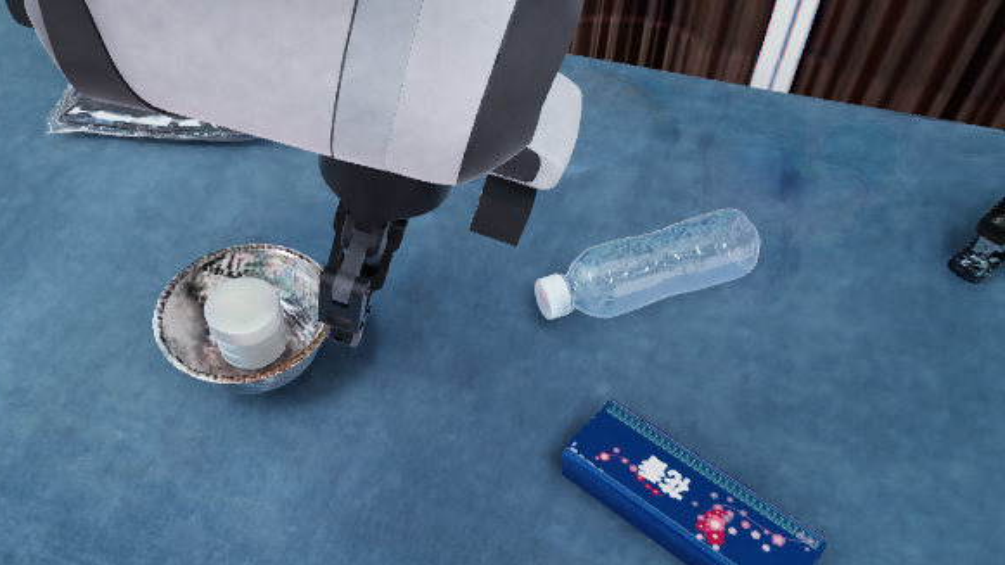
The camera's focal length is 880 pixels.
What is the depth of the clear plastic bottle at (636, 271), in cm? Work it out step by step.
True size ≈ 15.4 cm
Edge pixels: (569, 292), (757, 234)
Apparent size = sqrt((757 - 569)^2 + (292 - 234)^2) = 197 px
Distance = focal length * true size / apparent size = 880 * 15.4 / 197 = 68.8 cm
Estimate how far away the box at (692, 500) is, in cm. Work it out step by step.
True size ≈ 6.3 cm
Edge pixels: (660, 546), (717, 466)
Apparent size = sqrt((717 - 660)^2 + (546 - 466)^2) = 98 px
Distance = focal length * true size / apparent size = 880 * 6.3 / 98 = 56.6 cm
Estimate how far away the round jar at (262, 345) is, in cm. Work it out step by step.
True size ≈ 4.8 cm
Edge pixels: (224, 357), (286, 339)
Apparent size = sqrt((286 - 224)^2 + (357 - 339)^2) = 65 px
Distance = focal length * true size / apparent size = 880 * 4.8 / 65 = 65.0 cm
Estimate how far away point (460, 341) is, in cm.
67.9
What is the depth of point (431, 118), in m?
0.279
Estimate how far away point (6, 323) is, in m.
0.694
